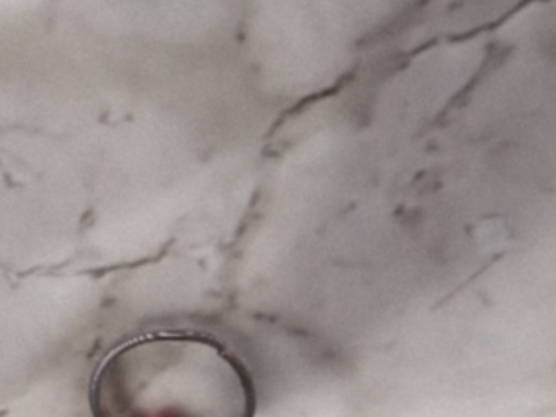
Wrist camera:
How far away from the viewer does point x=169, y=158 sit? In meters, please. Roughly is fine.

0.11 m

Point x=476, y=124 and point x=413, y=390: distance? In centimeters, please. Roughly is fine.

5 cm

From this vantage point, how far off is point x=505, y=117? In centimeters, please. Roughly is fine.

10 cm

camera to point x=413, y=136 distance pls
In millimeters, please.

106 mm

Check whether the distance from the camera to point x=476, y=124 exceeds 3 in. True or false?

true

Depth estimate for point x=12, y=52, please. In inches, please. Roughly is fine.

4 in

